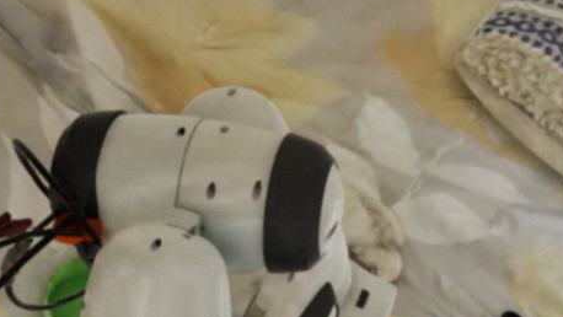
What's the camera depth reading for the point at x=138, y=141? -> Estimated at 39.1 inches.
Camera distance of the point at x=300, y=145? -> Depth: 39.0 inches.
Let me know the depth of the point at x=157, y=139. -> Approximately 39.1 inches.
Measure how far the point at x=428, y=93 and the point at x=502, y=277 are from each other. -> Straight line: 14.1 inches.
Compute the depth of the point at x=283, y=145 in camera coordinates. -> Approximately 38.8 inches.
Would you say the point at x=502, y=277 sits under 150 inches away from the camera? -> Yes
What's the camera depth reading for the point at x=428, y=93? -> Roughly 88.3 inches from the viewpoint.
